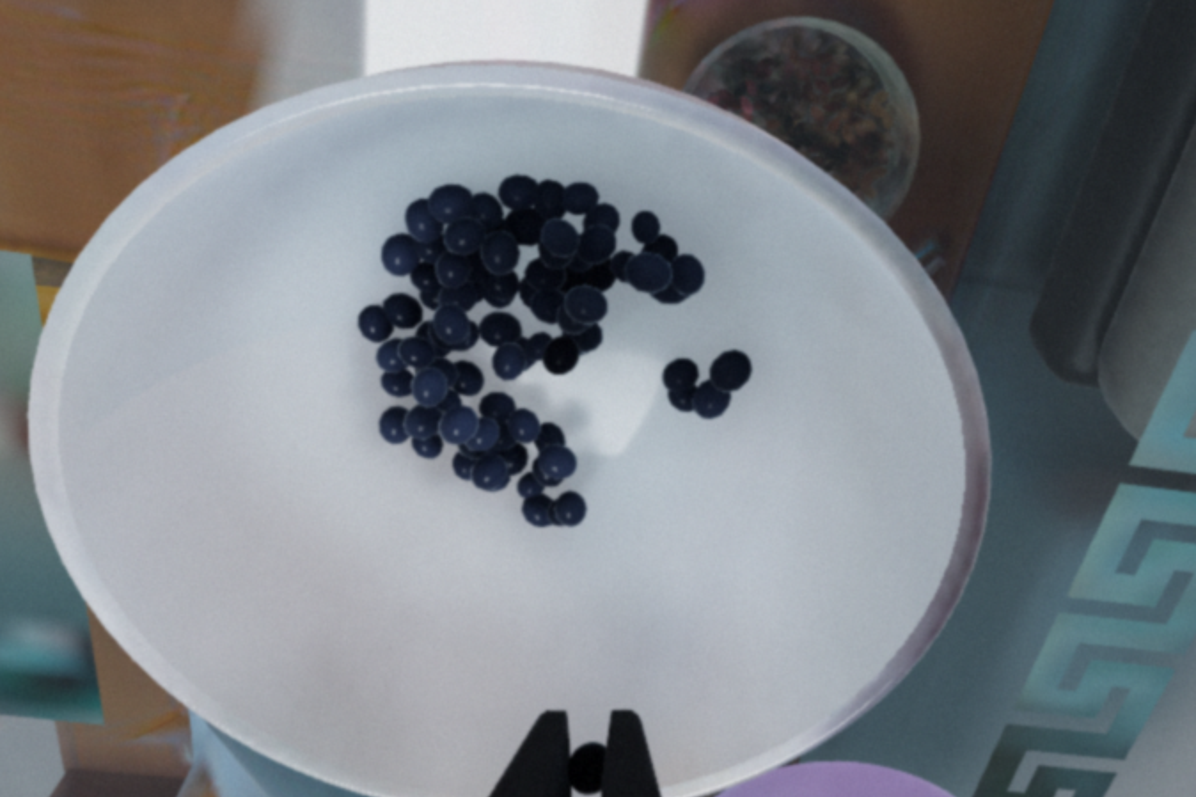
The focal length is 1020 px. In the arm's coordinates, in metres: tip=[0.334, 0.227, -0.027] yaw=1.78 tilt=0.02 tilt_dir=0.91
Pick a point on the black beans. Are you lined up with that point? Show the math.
Black beans: at (659, 270)
Going straight down, the gripper lands at: (612, 469)
Gap right in the picture ≈ 0.009 m
Gap up in the picture ≈ 0.044 m
Picture right, in the arm's axes = (cos(yaw), sin(yaw)) = (cos(1.78), sin(1.78)) = (-0.208, 0.978)
Picture up, in the arm's axes = (-sin(yaw), cos(yaw)) = (-0.978, -0.208)
Move = gap right * picture right + gap up * picture up = 0.009 * (-0.208, 0.978) + 0.044 * (-0.978, -0.208) = (-0.045, 0.000) m
New position = tip + move = (0.334, 0.227) + (-0.045, 0.000) = (0.289, 0.227) m
Distance to move = sqrt((-0.045)^2 + 0.000^2) = 0.045 m
Lined up (within 0.02 m)? 0.045 >= 0.02, so no
